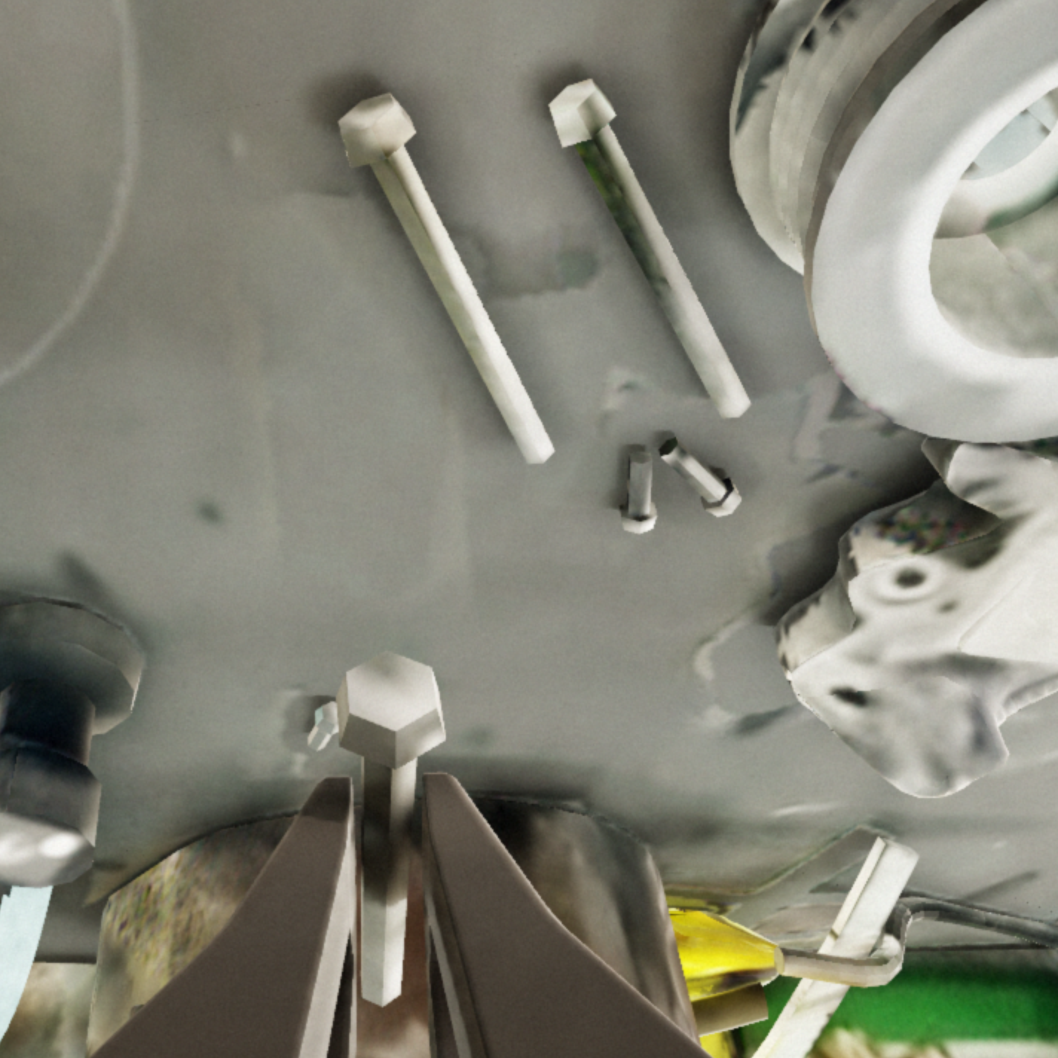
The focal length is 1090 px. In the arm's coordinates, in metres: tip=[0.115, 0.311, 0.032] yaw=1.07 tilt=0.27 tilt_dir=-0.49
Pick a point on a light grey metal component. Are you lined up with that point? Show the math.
Light grey metal component: pixel (1052, 608)
Spot straight below the gripper: (379, 394)
Gap right in the picture ≈ 0.107 m
Gap up in the picture ≈ -0.028 m
Picture right, in the arm's axes = (cos(yaw), sin(yaw)) = (cos(1.07), sin(1.07)) = (0.480, 0.877)
Picture up, in the arm's axes = (-sin(yaw), cos(yaw)) = (-0.877, 0.480)
Move = gap right × picture right + gap up × picture up = 0.107 × (0.480, 0.877) + (-0.028) × (-0.877, 0.480) = (0.076, 0.080) m
Goal = tip + move = (0.115, 0.311) + (0.076, 0.080) = (0.191, 0.391) m
Distance to move = √(0.076² + 0.080²) = 0.110 m
Lined up (within 0.02 m)? 0.110 ≥ 0.02, so no
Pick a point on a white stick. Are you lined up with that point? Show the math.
White stick: pixel (878, 868)
Spot straight below the gripper: (379, 394)
Gap right in the picture ≈ 0.113 m
Gap up in the picture ≈ -0.127 m
Picture right, in the arm's axes = (cos(yaw), sin(yaw)) = (cos(1.07), sin(1.07)) = (0.480, 0.877)
Picture up, in the arm's axes = (-sin(yaw), cos(yaw)) = (-0.877, 0.480)
Move = gap right × picture right + gap up × picture up = 0.113 × (0.480, 0.877) + (-0.127) × (-0.877, 0.480) = (0.166, 0.038) m
Goal = tip + move = (0.115, 0.311) + (0.166, 0.038) = (0.281, 0.349) m
Distance to move = √(0.166² + 0.038²) = 0.170 m
Lined up (within 0.02 m)? 0.170 ≥ 0.02, so no
